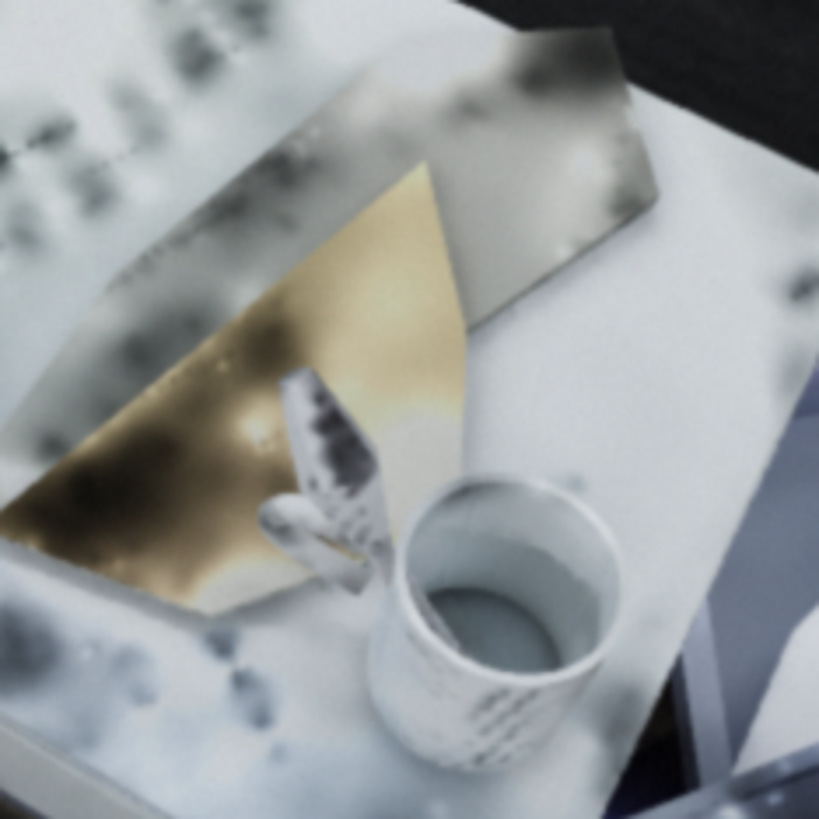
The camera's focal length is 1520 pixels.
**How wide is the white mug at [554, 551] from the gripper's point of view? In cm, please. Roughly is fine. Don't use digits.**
six centimetres

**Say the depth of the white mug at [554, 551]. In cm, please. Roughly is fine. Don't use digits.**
forty-eight centimetres

